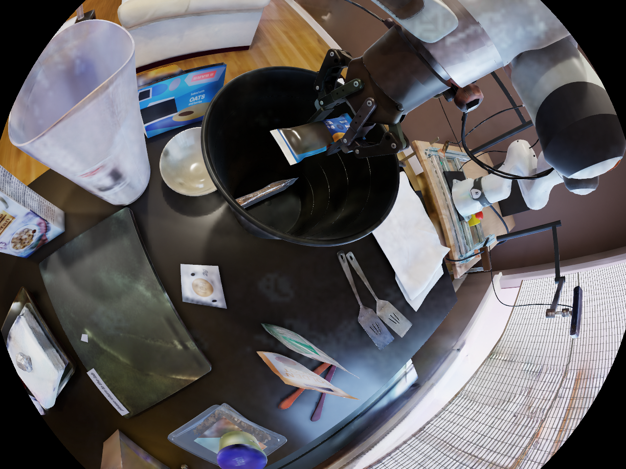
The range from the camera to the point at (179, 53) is 110.4 cm.
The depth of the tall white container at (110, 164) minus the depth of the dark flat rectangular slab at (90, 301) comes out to -6.9 cm.
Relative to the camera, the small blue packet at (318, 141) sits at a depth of 25.5 cm.
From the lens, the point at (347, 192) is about 39.7 cm away.
